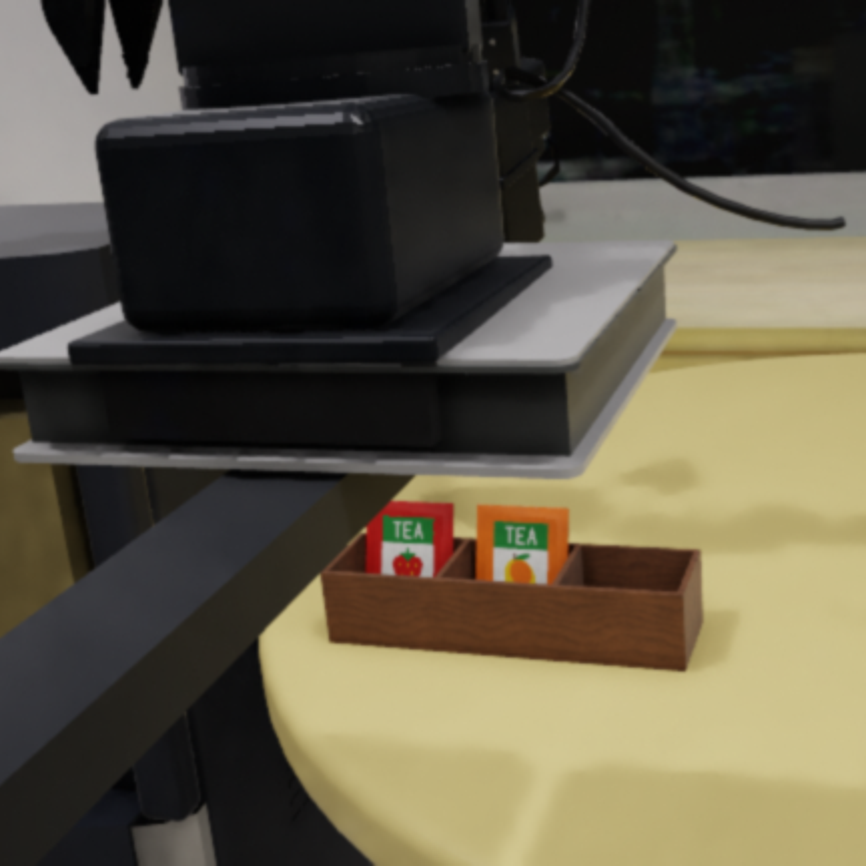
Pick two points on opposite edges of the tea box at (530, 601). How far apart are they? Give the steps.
Physical size: about 24.8 cm
Edges: (322, 591), (703, 611)
Apparent size = sqrt((703 - 322)^2 + (611 - 591)^2) = 382 px
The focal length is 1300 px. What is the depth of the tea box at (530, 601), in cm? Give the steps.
Distance = focal length * physical size / apparent size = 1300 * 24.8 / 382 = 84.4 cm
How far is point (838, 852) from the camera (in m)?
0.621
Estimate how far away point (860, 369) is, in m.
1.374
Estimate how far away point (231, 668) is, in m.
1.044
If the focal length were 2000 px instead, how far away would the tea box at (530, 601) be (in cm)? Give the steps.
Distance = focal length * physical size / apparent size = 2000 * 24.8 / 382 = 129.8 cm
